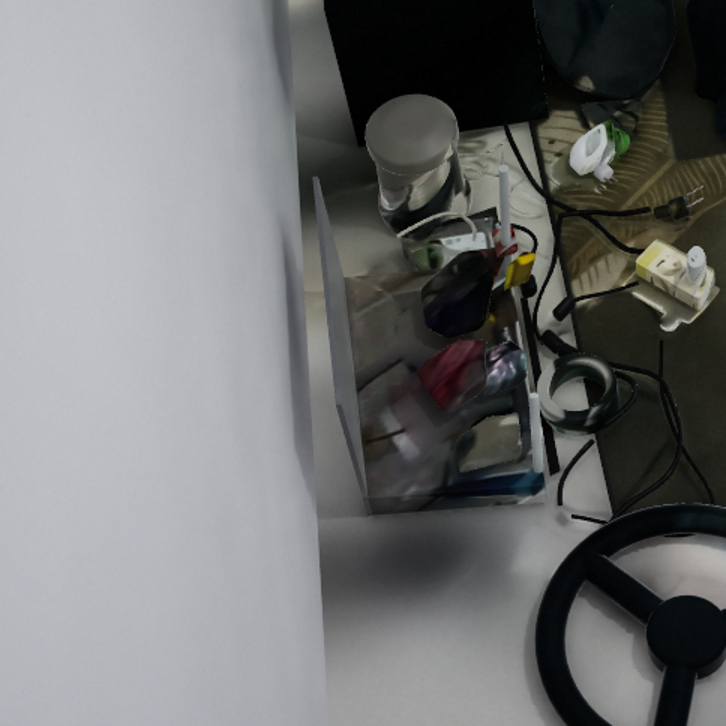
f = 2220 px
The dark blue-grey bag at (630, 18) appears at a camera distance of 3.54 m.
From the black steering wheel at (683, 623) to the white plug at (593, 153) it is 0.83 m.
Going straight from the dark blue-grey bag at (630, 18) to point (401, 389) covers 0.76 m.
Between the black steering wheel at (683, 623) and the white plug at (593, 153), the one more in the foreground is the black steering wheel.
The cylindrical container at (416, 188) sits 3.35 m from the camera.
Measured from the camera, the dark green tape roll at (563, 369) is 3.23 m away.
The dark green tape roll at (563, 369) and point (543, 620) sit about 0.41 m from each other.
